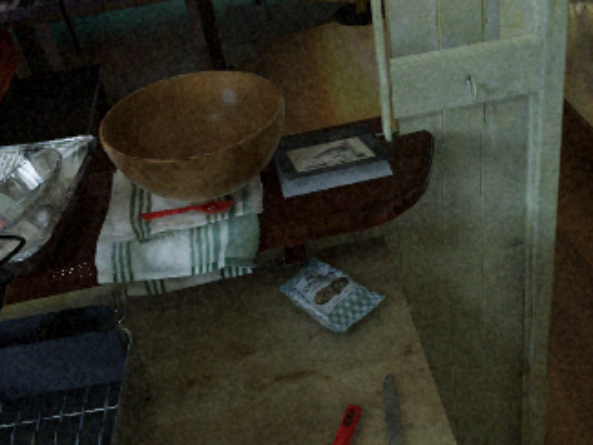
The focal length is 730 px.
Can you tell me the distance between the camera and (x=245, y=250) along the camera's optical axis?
3.426 feet

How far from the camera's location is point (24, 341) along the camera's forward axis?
1016 millimetres

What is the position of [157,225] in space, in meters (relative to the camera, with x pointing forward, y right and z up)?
(1.085, -0.206, -0.004)

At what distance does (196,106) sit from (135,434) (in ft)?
1.829

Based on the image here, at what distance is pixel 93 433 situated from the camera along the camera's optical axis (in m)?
0.978

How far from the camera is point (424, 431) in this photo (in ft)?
3.052

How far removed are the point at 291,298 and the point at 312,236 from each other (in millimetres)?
118

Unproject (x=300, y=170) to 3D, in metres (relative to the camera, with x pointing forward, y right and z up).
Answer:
(1.132, 0.006, 0.081)

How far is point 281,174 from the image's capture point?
3.831 feet

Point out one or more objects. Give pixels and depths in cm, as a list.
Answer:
- snack packet [322, 279]: 112.7 cm
- dark grey rectangle [294, 166]: 114.6 cm
- wooden bowl [197, 123]: 123.4 cm

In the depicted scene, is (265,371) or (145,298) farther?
(145,298)

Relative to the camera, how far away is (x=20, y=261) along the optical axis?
1.040 meters

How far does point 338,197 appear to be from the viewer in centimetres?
109.7

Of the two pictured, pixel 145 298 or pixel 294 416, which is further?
pixel 145 298

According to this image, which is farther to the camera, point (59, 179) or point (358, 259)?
point (358, 259)

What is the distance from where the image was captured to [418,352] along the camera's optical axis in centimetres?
103.5

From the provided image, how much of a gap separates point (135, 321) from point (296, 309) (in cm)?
26.4

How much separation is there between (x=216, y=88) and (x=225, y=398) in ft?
1.675
